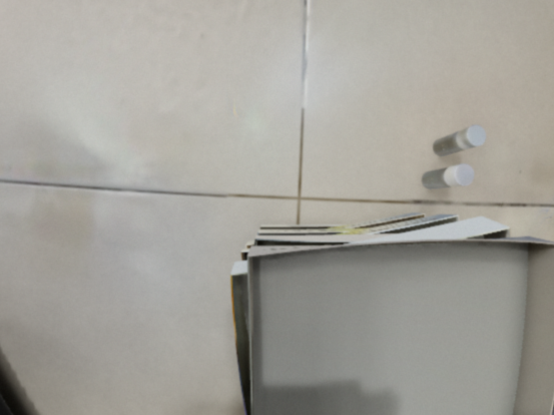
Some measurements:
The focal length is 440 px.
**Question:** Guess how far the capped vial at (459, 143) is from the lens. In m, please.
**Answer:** 0.345 m

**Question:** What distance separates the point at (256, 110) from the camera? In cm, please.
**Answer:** 40.6 cm

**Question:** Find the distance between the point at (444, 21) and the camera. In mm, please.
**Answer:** 408 mm

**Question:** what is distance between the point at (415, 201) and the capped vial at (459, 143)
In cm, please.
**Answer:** 8.2 cm

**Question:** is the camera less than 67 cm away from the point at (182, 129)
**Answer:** yep

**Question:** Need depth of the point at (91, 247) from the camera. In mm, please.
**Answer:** 406 mm

